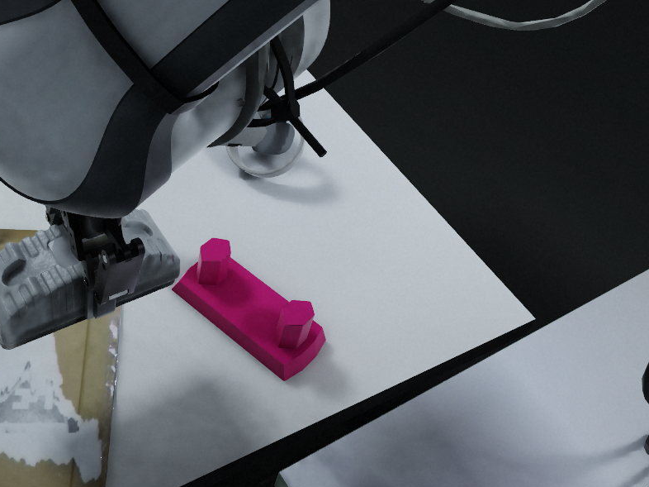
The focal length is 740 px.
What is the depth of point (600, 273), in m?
1.885
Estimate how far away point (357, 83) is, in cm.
231.5
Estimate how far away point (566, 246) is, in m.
1.935
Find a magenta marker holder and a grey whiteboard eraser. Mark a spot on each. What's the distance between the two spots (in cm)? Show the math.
Magenta marker holder: pixel (238, 303), depth ~ 67.7 cm
Grey whiteboard eraser: pixel (43, 291), depth ~ 50.7 cm
Gap across the image ~ 12.9 cm
Depth gap = 67.7 - 50.7 = 17.0 cm
Straight-line distance = sqrt(gap across the image**2 + depth gap**2) = sqrt(12.9**2 + 17.0**2) = 21.3 cm
